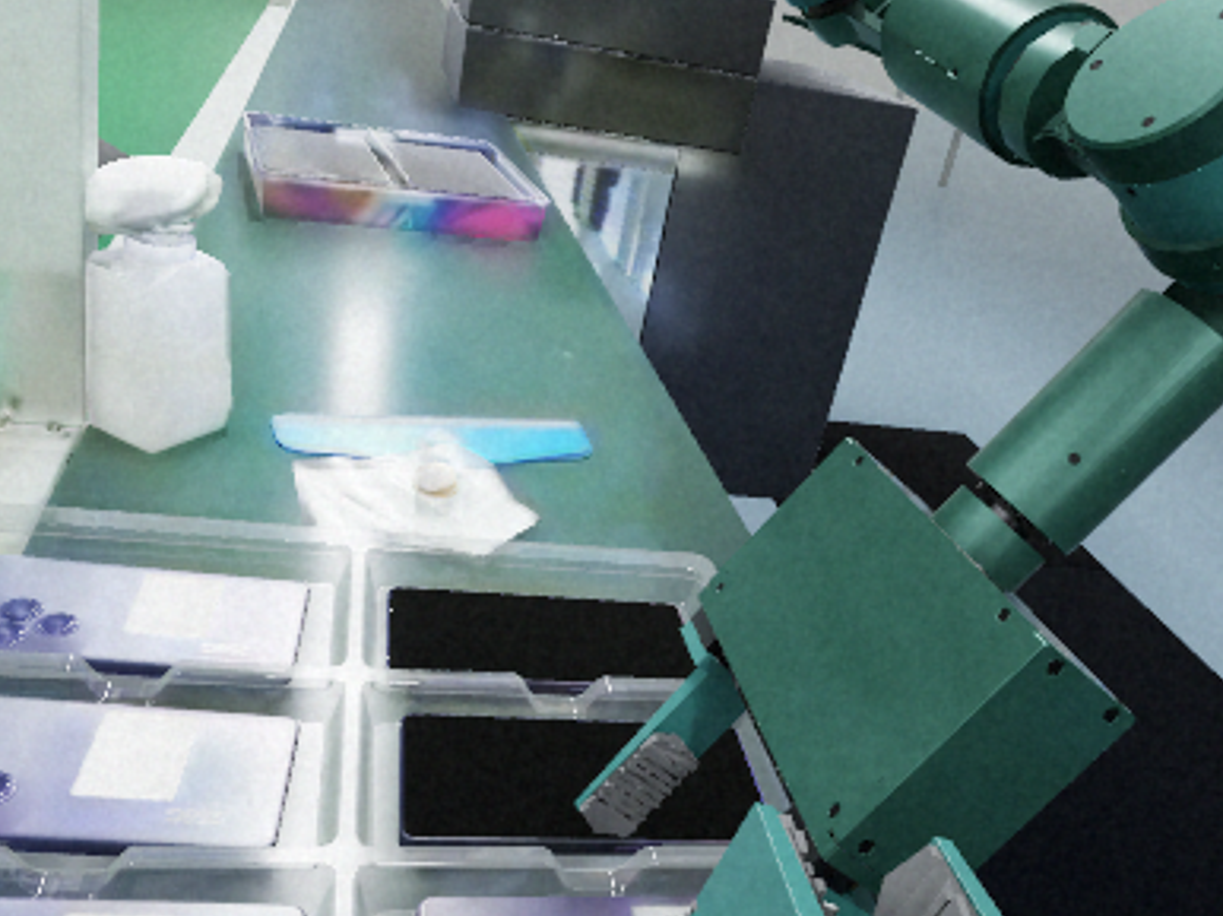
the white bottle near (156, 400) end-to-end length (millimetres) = 137
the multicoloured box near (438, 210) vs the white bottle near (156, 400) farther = multicoloured box
